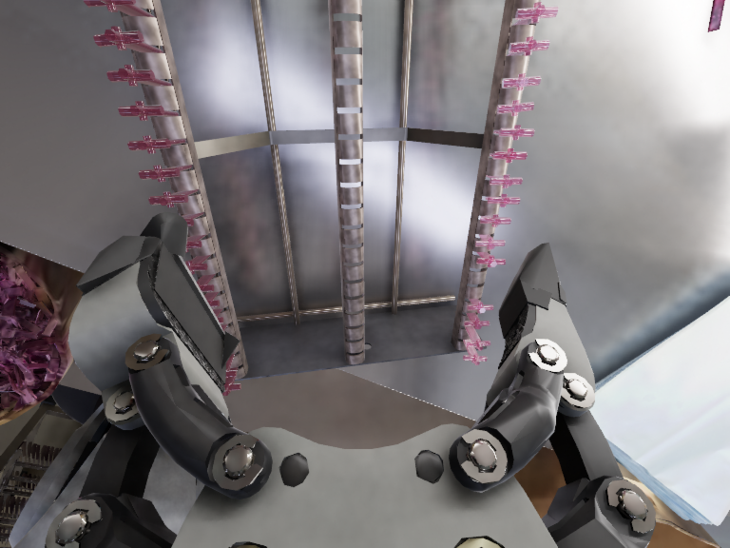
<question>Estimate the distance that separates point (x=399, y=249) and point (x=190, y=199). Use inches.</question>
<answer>Around 6.0 in, point to point.</answer>
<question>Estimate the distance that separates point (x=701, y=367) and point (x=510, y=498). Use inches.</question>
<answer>Around 20.6 in, point to point.</answer>
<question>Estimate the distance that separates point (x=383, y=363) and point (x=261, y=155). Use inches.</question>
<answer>Around 8.9 in, point to point.</answer>
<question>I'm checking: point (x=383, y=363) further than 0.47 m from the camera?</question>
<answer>Nope</answer>
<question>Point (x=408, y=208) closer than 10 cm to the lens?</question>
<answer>Nope</answer>
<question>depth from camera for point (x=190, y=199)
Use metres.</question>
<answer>I'd say 0.172 m.</answer>
